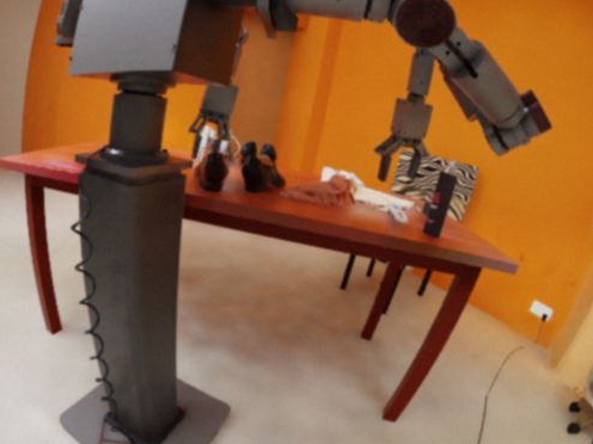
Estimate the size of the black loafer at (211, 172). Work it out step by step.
Actual size ≈ 9.6 cm
Endpoints: (202, 187), (223, 155)
Apparent size = √((223 − 202)² + (187 − 155)²) = 38 px
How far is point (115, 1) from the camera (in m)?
0.364
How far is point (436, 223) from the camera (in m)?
0.708
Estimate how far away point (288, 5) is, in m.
0.359
